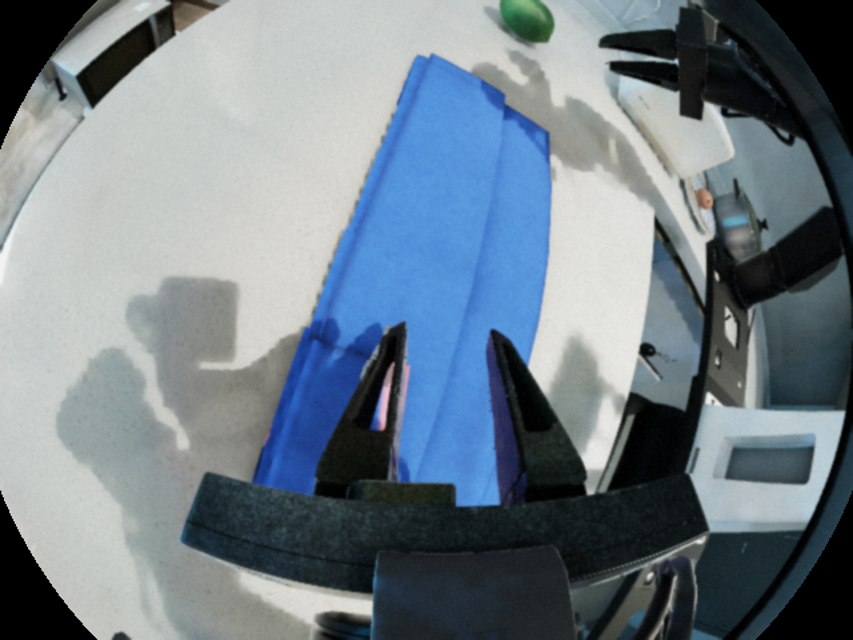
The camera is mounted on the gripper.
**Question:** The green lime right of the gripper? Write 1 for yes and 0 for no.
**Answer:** 1

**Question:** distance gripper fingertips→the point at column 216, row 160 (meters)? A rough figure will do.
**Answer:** 0.18 m

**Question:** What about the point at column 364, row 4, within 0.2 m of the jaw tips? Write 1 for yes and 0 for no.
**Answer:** 0

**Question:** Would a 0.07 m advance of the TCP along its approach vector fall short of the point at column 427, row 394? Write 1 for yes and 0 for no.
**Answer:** 0

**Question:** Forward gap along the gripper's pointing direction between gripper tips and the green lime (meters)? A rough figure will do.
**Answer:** 0.34 m

